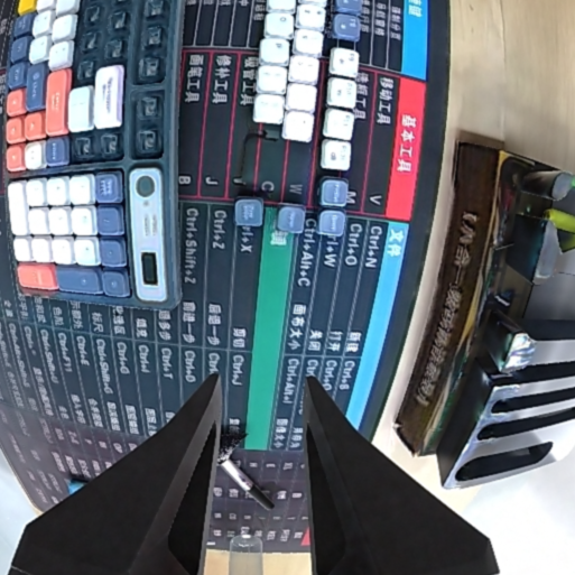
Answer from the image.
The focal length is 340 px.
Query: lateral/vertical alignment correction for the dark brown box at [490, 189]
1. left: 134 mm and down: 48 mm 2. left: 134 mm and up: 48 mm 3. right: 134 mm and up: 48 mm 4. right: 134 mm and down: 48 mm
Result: 3
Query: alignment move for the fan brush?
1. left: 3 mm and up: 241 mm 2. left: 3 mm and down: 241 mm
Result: 2
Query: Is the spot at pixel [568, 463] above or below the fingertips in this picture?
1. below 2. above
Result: 1
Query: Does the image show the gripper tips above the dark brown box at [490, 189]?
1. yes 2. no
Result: 2
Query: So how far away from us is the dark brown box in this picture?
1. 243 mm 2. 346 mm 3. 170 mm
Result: 3
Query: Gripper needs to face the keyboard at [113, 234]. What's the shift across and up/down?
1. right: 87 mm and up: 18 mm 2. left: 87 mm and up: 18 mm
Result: 2
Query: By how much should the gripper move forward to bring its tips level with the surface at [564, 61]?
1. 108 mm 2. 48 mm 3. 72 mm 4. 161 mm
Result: 4
